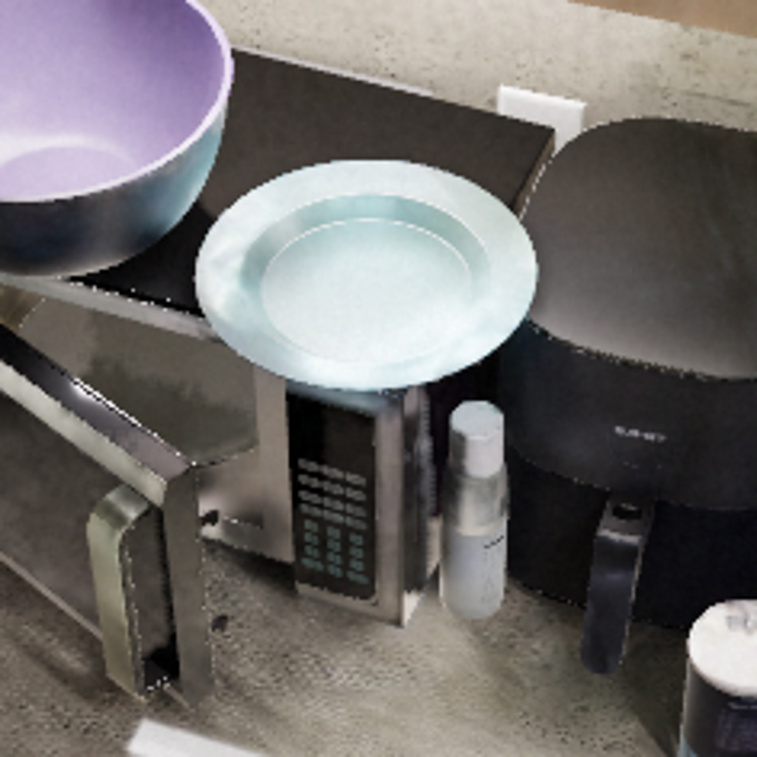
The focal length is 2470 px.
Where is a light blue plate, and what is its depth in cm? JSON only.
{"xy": [312, 303], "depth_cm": 181.7}
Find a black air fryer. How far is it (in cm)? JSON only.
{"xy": [652, 319], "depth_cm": 177.3}
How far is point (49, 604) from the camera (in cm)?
201.9
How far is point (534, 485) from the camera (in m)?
1.889
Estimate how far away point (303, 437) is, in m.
1.821
